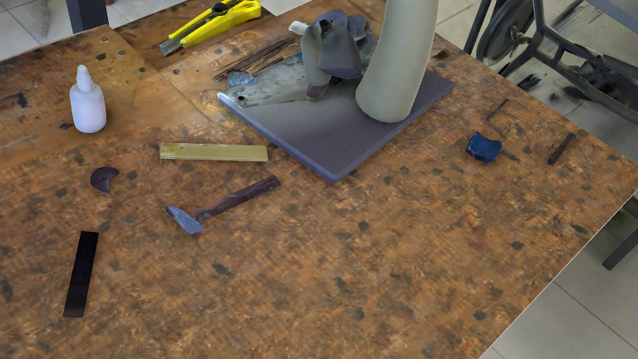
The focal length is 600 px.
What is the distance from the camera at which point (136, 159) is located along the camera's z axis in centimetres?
57.7

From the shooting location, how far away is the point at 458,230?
56.6 cm

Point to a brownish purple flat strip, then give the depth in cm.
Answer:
[258,189], 56.9 cm

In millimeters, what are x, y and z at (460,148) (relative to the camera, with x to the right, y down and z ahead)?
(151, -33, 637)

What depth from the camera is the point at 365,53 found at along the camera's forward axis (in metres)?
0.71

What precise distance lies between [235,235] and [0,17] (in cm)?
184.4

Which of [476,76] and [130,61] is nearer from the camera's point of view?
[130,61]

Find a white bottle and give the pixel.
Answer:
(80, 101)

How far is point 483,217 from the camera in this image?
58.0cm

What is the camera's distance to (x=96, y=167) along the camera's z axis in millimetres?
565

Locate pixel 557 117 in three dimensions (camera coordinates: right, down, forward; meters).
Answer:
(0.274, -0.071, 0.686)

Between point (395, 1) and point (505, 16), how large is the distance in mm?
1198

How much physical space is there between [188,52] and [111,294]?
0.33m

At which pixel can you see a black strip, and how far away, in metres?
[78,275], 0.487 metres

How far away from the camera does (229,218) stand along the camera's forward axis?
0.55 meters

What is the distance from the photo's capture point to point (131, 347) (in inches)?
17.92

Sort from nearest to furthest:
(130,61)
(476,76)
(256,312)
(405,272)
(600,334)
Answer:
1. (256,312)
2. (405,272)
3. (130,61)
4. (476,76)
5. (600,334)

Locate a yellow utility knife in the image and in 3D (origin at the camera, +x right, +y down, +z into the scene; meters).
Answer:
[218, 21], at (-0.123, -0.193, 0.728)

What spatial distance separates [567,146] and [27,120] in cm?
56.6

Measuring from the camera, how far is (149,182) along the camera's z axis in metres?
0.56

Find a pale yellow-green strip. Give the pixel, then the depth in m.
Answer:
[208,152], 0.590 m

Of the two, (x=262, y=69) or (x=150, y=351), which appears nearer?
(x=150, y=351)
